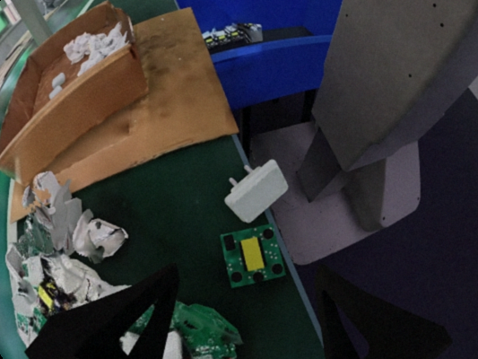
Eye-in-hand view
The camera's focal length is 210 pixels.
- How far do I shift left or right to line up with the cardboard sheet at (131, 137) in inches? Positive means right.
= -5.4
- In which lateral direction, left or right, does the green circuit board at (262, 250) sit relative to the gripper?
= right
- How much approach distance remains between the fingertips and the cardboard sheet at (131, 137) in inches?
= 5.1
- how far sideways is the spot at pixel (441, 67) from the tool tip
[inches] Positive means right.
= 7.6
- how should the end effector move to reach the spot at pixel (350, 92), relative to itself
[inches] Count right and up and forward as positive.
= [6.2, 4.5, 9.6]
